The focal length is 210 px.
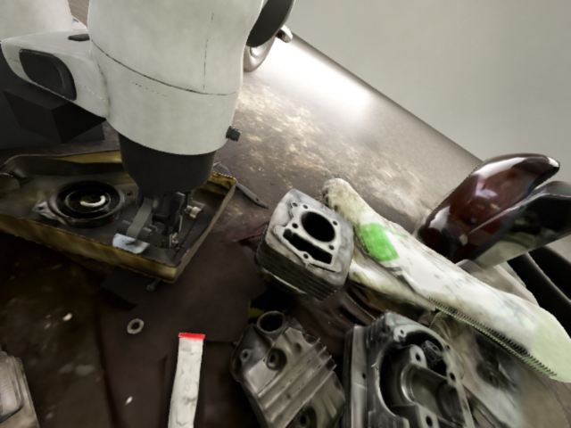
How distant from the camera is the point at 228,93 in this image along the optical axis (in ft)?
0.455

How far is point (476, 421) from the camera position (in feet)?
1.094

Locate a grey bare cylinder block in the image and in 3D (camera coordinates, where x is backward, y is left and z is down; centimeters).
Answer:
(298, 245), at (-30.6, -1.9, 4.6)

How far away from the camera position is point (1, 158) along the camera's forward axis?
29.5cm

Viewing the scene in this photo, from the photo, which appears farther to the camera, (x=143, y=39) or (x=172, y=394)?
(x=172, y=394)

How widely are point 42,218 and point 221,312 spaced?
0.246 meters

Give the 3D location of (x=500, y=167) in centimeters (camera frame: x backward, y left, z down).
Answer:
(-51.6, -52.3, -11.4)

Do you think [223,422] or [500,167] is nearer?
[223,422]

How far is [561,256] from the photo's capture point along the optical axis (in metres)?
0.802

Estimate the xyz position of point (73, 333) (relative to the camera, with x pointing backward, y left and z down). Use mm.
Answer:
(-215, 215, 121)

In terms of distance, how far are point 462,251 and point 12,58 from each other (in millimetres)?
711

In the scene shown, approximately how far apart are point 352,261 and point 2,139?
0.576 meters

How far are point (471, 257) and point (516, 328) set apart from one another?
0.156 metres

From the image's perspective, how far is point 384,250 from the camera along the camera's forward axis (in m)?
0.427

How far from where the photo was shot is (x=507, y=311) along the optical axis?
1.237 ft

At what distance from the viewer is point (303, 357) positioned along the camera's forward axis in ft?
0.802

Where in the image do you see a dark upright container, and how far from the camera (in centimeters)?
[551, 202], 40.0 centimeters

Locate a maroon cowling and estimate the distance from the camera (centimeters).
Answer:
(514, 184), 48.2 centimeters

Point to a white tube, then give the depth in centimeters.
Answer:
[186, 366], 22.5 centimeters

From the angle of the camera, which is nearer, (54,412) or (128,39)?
(128,39)

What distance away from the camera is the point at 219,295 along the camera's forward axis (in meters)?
0.294
